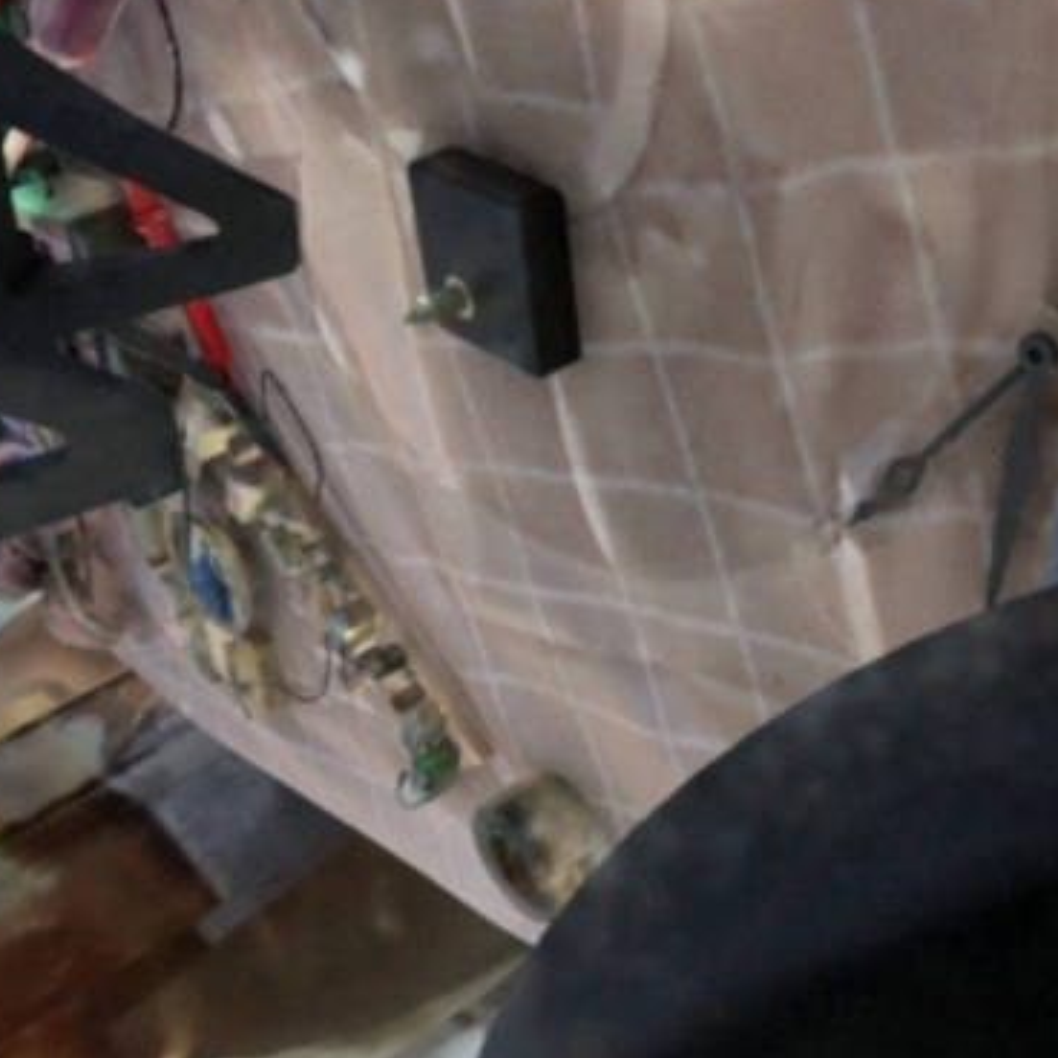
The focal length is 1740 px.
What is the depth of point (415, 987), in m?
0.863
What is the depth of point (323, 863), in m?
0.983
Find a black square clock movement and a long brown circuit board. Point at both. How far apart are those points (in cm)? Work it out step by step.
Black square clock movement: pixel (464, 205), depth ≈ 40.8 cm
Long brown circuit board: pixel (251, 464), depth ≈ 57.9 cm
Gap in the image plane ≈ 10.9 cm
Depth gap = 57.9 - 40.8 = 17.1 cm
Total distance = sqrt(gap in the image plane^2 + depth gap^2) = sqrt(10.9^2 + 17.1^2) = 20.3 cm
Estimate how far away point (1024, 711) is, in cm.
10.0
